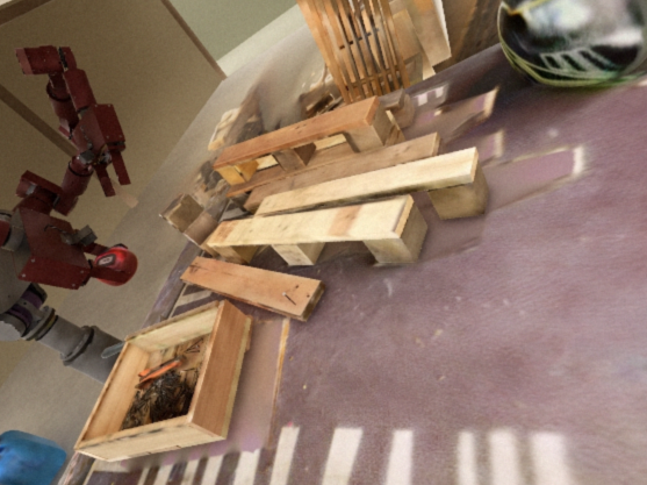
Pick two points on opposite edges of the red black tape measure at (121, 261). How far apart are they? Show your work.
True span ≈ 7.3 cm
Opposite edges: (103, 250), (135, 270)
Apparent span = √((135 − 103)² + (270 − 250)²) = 38 px
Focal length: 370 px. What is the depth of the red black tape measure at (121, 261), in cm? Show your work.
Depth = focal length × true span / apparent span = 370 × 7.3 / 38 = 71.1 cm
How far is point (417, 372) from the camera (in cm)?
54.2
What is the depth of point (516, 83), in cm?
85.9
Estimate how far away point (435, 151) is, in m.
0.744
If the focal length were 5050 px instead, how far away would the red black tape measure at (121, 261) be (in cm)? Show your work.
Depth = focal length × true span / apparent span = 5050 × 7.3 / 38 = 970.1 cm
